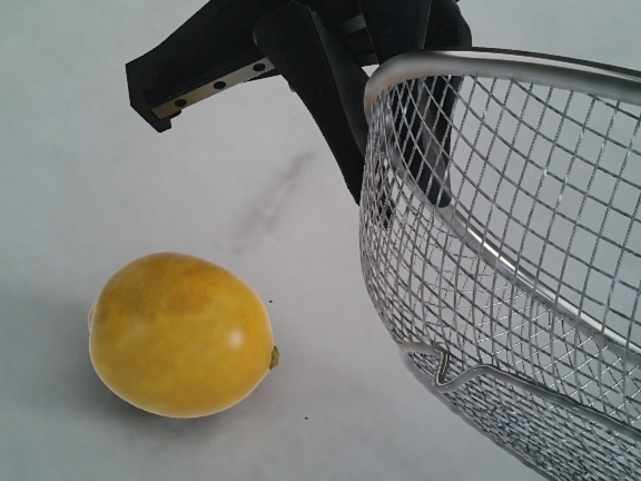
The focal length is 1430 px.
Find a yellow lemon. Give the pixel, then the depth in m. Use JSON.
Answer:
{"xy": [200, 346], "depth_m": 0.480}

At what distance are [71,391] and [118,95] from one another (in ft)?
0.597

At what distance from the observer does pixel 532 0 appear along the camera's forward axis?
0.735 m

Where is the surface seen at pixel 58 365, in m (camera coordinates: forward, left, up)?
(0.531, 0.098, -0.047)

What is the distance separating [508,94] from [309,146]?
323 mm

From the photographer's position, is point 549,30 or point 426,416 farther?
point 549,30

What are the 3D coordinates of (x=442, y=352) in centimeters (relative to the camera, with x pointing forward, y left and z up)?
(34.8, -3.0, -2.7)

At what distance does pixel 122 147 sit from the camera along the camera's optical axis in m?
0.628

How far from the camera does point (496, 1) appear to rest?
73.3 cm

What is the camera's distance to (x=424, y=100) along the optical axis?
0.454m

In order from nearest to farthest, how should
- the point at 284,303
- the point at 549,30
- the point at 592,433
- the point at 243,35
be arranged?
the point at 592,433 < the point at 243,35 < the point at 284,303 < the point at 549,30

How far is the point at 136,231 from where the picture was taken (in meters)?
0.588

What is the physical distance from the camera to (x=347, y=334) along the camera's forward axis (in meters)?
0.551

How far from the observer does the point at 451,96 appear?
0.461 m

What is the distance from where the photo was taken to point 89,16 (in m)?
0.703

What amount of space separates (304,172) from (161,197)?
2.52 inches

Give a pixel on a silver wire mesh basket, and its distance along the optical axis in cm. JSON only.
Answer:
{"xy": [521, 66], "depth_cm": 31.1}

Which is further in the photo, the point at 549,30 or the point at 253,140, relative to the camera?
the point at 549,30

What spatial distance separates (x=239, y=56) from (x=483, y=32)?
0.830 ft
